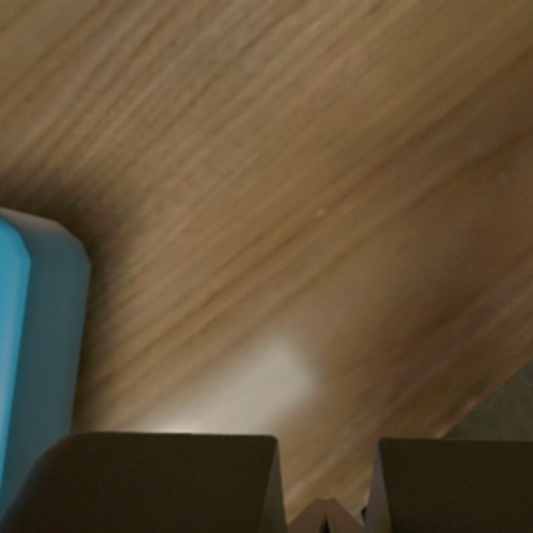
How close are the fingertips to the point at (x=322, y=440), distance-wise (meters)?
0.043 m

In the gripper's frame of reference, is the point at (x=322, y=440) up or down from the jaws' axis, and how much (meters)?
down 0.015 m

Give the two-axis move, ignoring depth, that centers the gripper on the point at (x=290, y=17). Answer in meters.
left 0.013 m / up 0.111 m

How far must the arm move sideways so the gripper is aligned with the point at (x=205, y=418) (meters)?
left 0.041 m

